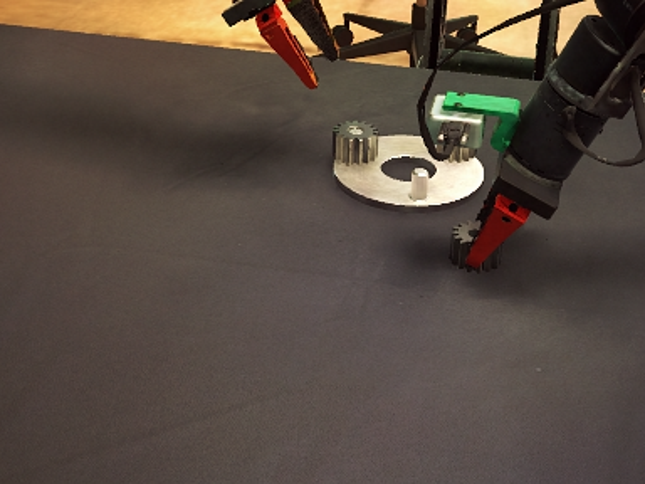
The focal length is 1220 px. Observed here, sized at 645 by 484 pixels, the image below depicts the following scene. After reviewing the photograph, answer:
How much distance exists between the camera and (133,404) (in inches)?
32.66

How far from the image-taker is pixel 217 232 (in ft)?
3.370

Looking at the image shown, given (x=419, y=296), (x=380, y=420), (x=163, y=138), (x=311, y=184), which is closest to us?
(x=380, y=420)

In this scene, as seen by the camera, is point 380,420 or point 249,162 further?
point 249,162

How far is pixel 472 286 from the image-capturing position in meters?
0.966

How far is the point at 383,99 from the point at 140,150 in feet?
0.878

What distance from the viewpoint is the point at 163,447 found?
2.599 feet

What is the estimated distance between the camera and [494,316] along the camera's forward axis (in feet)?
3.054

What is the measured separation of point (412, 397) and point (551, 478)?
115 mm

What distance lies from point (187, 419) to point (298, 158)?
390 millimetres

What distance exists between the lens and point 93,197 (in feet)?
3.522

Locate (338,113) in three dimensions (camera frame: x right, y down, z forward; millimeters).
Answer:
(16, -130, 1235)

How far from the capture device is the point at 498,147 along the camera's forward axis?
36.73 inches

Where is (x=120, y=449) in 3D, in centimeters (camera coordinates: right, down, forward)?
(-13.1, 13.4, 79.0)

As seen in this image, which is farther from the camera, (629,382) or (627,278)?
(627,278)

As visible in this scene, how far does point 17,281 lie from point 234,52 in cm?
49.5

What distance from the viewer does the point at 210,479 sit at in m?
0.767
